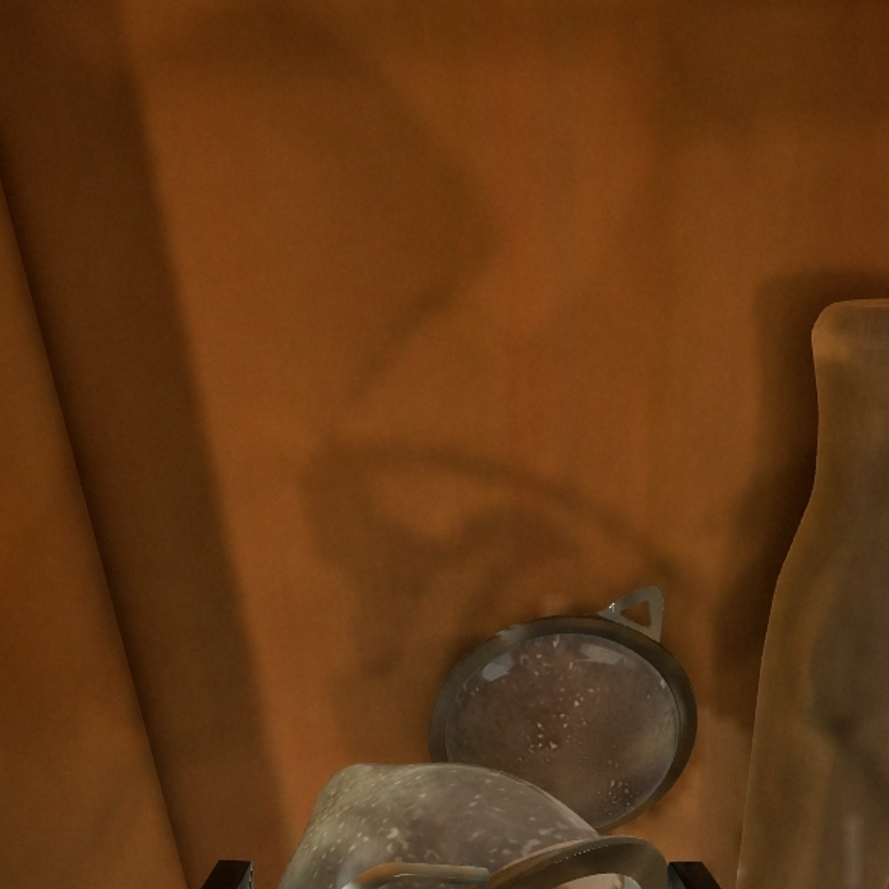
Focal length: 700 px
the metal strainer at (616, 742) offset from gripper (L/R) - 4.1 centimeters right
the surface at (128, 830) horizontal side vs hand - left
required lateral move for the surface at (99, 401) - left
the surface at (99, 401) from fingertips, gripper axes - 8.8 centimeters left, then 10.8 centimeters up, then 1.0 centimeters forward
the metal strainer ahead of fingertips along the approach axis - 2.3 centimeters
